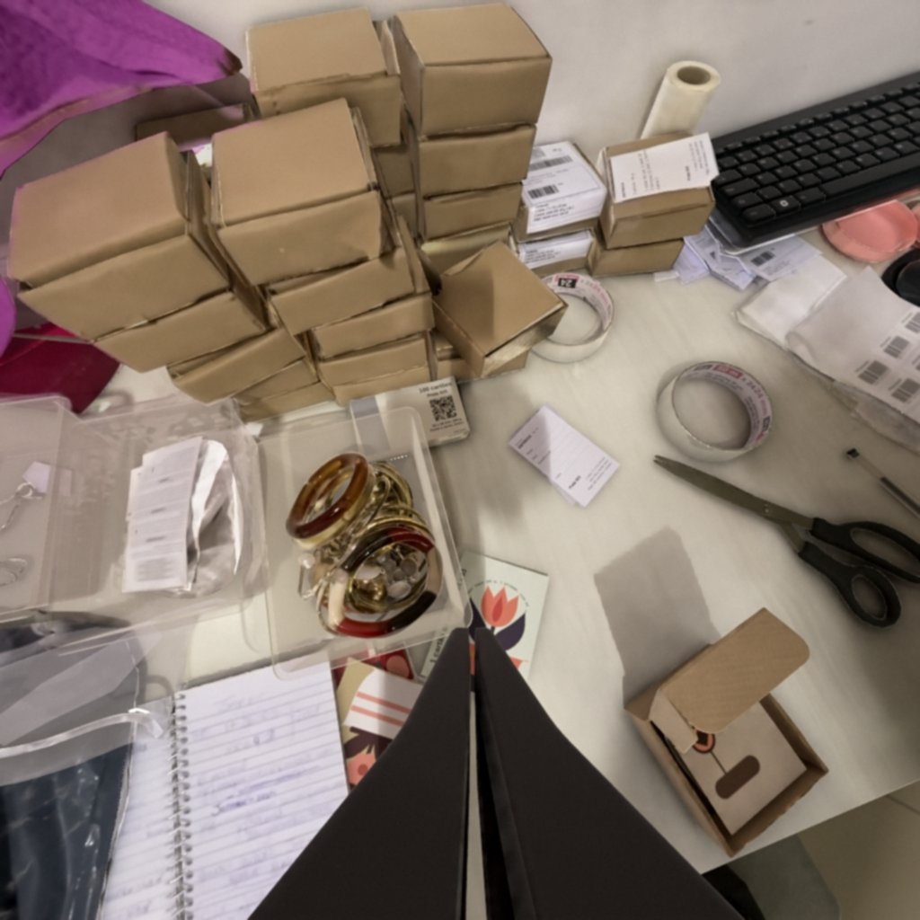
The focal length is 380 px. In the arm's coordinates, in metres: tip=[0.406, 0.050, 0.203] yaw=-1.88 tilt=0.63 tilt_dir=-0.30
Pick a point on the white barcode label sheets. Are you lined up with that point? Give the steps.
White barcode label sheets: pixel (863, 348)
Going straight down, the gripper lands at: (465, 612)
Error right in the image ≈ 0.338 m
Error up in the image ≈ 0.209 m
Image right, in the arm's axes = (cos(yaw), sin(yaw)) = (cos(-1.88), sin(-1.88)) = (-0.304, -0.953)
Image up, in the arm's axes = (-sin(yaw), cos(yaw)) = (0.953, -0.304)
Move = error right × image right + error up × image up = 0.338 × (-0.304, -0.953) + 0.209 × (0.953, -0.304) = (0.096, -0.386) m
New position = tip + move = (0.406, 0.050) + (0.096, -0.386) = (0.502, -0.336) m
Length of the move = √(0.096² + (-0.386)²) = 0.398 m
Lined up (within 0.02 m)? 0.398 ≥ 0.02, so no
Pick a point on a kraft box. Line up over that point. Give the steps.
Kraft box: pixel (484, 289)
Going straight down, the gripper lands at: (465, 612)
Error right in the image ≈ 0.014 m
Error up in the image ≈ 0.228 m
Image right, in the arm's axes = (cos(yaw), sin(yaw)) = (cos(-1.88), sin(-1.88)) = (-0.304, -0.953)
Image up, in the arm's axes = (-sin(yaw), cos(yaw)) = (0.953, -0.304)
Move = error right × image right + error up × image up = 0.014 × (-0.304, -0.953) + 0.228 × (0.953, -0.304) = (0.213, -0.083) m
New position = tip + move = (0.406, 0.050) + (0.213, -0.083) = (0.619, -0.033) m
Length of the move = √(0.213² + (-0.083)²) = 0.229 m
Lined up to begin with (within 0.02 m)? 0.229 ≥ 0.02, so no
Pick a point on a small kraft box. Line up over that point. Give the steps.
Small kraft box: pixel (774, 658)
Going straight down, the gripper lands at: (465, 612)
Error right in the image ≈ 0.143 m
Error up in the image ≈ -0.016 m
Image right, in the arm's axes = (cos(yaw), sin(yaw)) = (cos(-1.88), sin(-1.88)) = (-0.304, -0.953)
Image up, in the arm's axes = (-sin(yaw), cos(yaw)) = (0.953, -0.304)
Move = error right × image right + error up × image up = 0.143 × (-0.304, -0.953) + (-0.016) × (0.953, -0.304) = (-0.059, -0.131) m
New position = tip + move = (0.406, 0.050) + (-0.059, -0.131) = (0.347, -0.081) m
Length of the move = √((-0.059)² + (-0.131)²) = 0.144 m
Lined up to begin with (within 0.02 m)? 0.144 ≥ 0.02, so no
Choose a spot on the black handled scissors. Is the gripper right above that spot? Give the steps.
Black handled scissors: pixel (834, 573)
Going straight down, the gripper lands at: (465, 612)
Error right in the image ≈ 0.267 m
Error up in the image ≈ 0.025 m
Image right, in the arm's axes = (cos(yaw), sin(yaw)) = (cos(-1.88), sin(-1.88)) = (-0.304, -0.953)
Image up, in the arm's axes = (-sin(yaw), cos(yaw)) = (0.953, -0.304)
Move = error right × image right + error up × image up = 0.267 × (-0.304, -0.953) + 0.025 × (0.953, -0.304) = (-0.057, -0.262) m
New position = tip + move = (0.406, 0.050) + (-0.057, -0.262) = (0.349, -0.212) m
Length of the move = √((-0.057)² + (-0.262)²) = 0.268 m
Lined up (within 0.02 m)? 0.268 ≥ 0.02, so no
